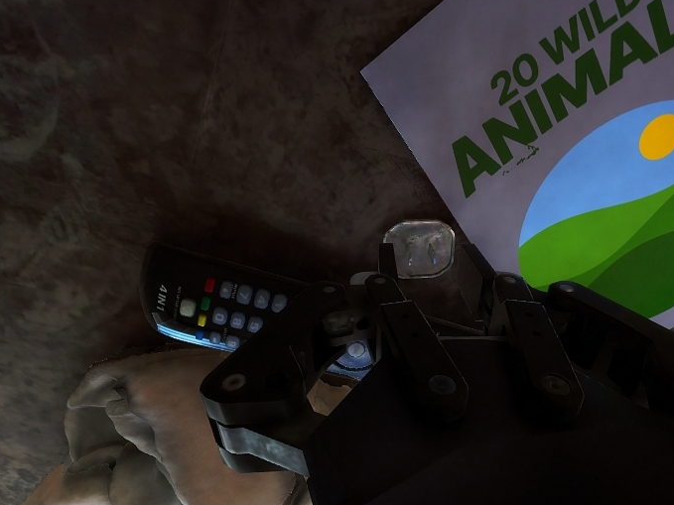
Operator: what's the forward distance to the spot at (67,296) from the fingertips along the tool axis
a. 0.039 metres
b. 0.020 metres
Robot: b
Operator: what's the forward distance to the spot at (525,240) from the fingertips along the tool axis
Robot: 0.017 metres
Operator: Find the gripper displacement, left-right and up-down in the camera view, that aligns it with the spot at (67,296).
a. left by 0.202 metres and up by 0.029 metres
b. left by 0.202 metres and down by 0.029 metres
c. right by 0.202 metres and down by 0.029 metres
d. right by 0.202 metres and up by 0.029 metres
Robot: b
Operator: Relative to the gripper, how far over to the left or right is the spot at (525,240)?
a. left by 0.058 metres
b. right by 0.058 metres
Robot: b
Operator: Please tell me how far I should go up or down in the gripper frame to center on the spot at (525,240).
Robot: Up by 0.003 metres
